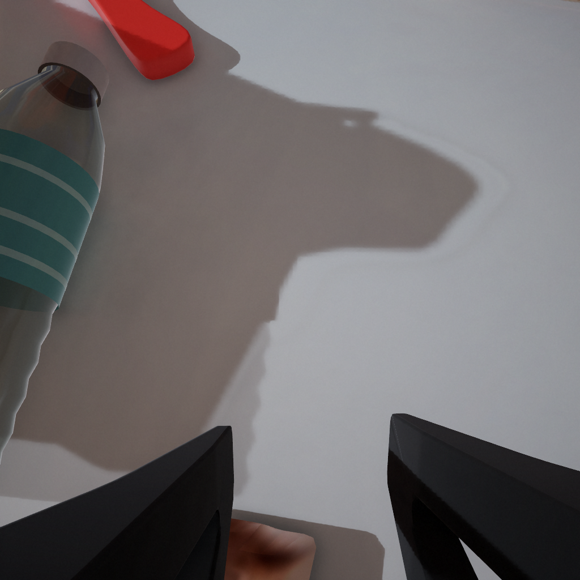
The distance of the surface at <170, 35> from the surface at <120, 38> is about 3 centimeters.
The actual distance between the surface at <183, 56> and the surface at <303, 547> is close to 26 centimeters.
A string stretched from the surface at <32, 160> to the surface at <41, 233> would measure 3 centimeters.
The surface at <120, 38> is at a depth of 24 centimeters.
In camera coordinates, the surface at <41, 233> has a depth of 16 centimeters.
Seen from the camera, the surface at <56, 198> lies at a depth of 17 centimeters.
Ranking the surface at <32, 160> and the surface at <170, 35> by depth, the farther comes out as the surface at <170, 35>.
